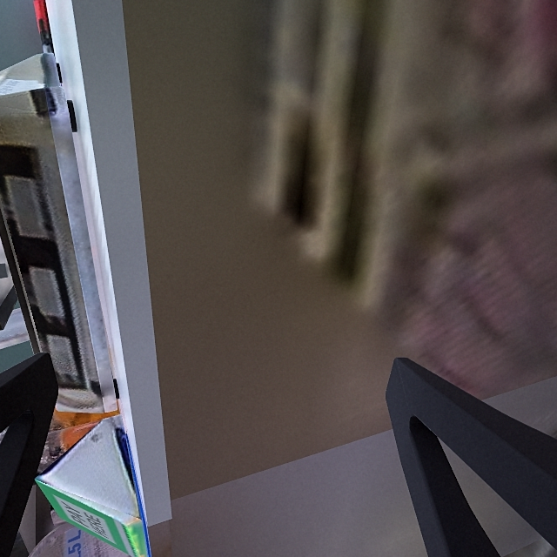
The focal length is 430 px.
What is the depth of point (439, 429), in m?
0.088
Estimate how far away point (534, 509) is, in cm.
6.2
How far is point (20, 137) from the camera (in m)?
0.339
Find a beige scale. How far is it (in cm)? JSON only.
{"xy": [53, 259], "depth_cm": 39.7}
